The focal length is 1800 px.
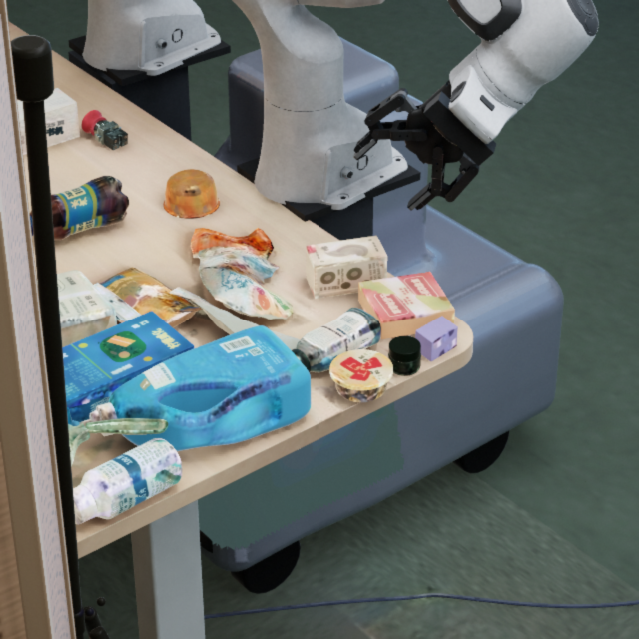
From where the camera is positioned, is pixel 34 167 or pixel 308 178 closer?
pixel 34 167

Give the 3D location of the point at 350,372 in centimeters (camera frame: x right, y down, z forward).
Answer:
(3.7, 6.4, 214.6)

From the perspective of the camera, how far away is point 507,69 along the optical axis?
206.5 centimetres

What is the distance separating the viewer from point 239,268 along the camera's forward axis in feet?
7.659

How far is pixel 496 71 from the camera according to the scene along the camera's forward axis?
2.069 meters

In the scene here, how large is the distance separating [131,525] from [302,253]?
56.6cm

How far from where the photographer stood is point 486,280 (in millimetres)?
2996

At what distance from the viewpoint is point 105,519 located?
1.978 m

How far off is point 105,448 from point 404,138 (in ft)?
1.681

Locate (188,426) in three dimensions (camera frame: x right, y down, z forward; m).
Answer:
(-0.148, 0.121, 2.030)

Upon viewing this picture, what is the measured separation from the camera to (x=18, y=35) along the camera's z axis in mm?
2971

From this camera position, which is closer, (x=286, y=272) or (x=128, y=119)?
(x=286, y=272)

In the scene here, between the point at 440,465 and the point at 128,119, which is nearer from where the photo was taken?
the point at 128,119

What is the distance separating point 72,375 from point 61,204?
382mm

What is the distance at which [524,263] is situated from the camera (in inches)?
120.13

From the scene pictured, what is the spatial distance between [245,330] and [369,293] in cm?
21.4

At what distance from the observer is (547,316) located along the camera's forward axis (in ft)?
9.846

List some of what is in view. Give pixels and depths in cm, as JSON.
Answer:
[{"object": "cola bottle", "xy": [101, 199], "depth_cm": 243.6}, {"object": "small purple box", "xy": [443, 329], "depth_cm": 222.0}, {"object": "translucent orange cup", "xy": [194, 197], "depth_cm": 248.3}, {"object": "red emergency stop button", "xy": [99, 123], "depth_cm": 266.2}]
